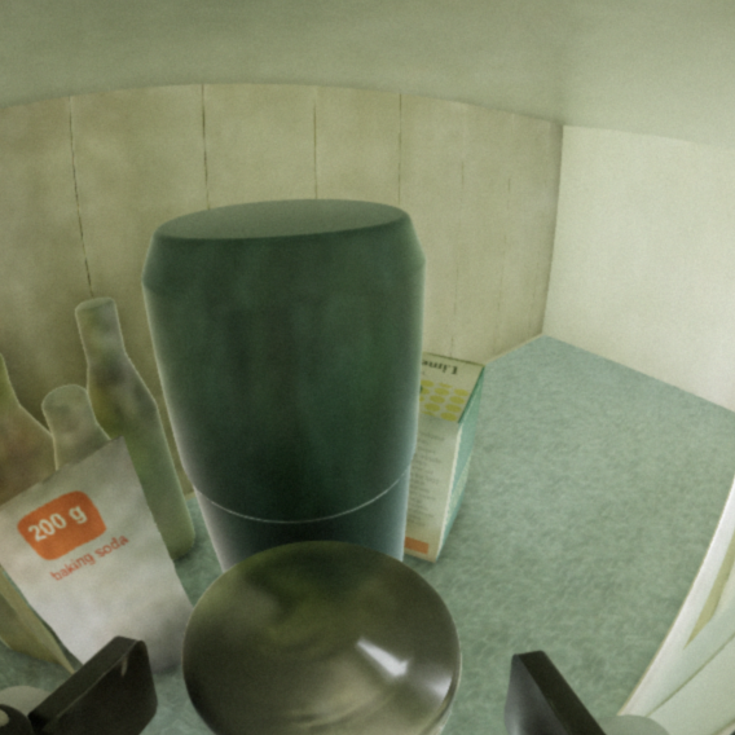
**Question:** What's the camera's distance to the dark green container at (x=329, y=431)? Answer in a sentence.
**Answer:** From the lens, the dark green container at (x=329, y=431) is about 114 millimetres away.

**Question:** The white pouch at (x=101, y=529) — depth? Answer in a sentence.
**Answer:** The camera sees the white pouch at (x=101, y=529) at a depth of 144 millimetres.

**Question:** If you measured from the camera, would the spot at (x=306, y=449) or the spot at (x=548, y=338) be closer? Answer in a sentence.
**Answer:** Weighing the spot at (x=306, y=449) against the spot at (x=548, y=338) for camera distance, the nearer is the spot at (x=306, y=449).

**Question:** Is the spot at (x=445, y=335) set back farther from the camera than the spot at (x=505, y=652)?
**Answer:** yes

**Question:** Going by depth from the camera, is the spot at (x=20, y=162) the nearer one relative to the spot at (x=634, y=582)?
**Answer:** yes

**Question:** please estimate depth for the spot at (x=475, y=110)
Answer in a sentence.
**Answer:** The distance from the camera to the spot at (x=475, y=110) comes out to 366 millimetres.

